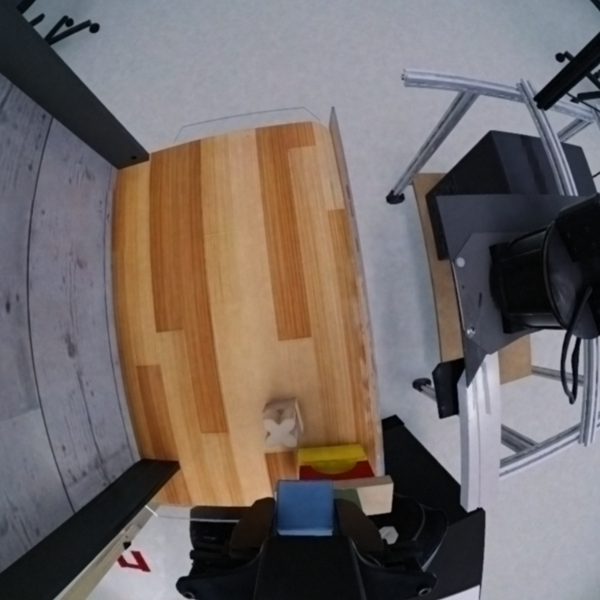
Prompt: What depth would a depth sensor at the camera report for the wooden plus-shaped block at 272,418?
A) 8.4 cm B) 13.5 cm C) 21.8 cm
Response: C

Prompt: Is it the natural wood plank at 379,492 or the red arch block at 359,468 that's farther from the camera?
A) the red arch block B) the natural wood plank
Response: A

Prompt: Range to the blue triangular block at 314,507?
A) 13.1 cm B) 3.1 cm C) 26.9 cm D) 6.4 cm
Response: A

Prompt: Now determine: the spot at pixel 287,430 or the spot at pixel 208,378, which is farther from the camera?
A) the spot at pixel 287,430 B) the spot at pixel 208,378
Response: B

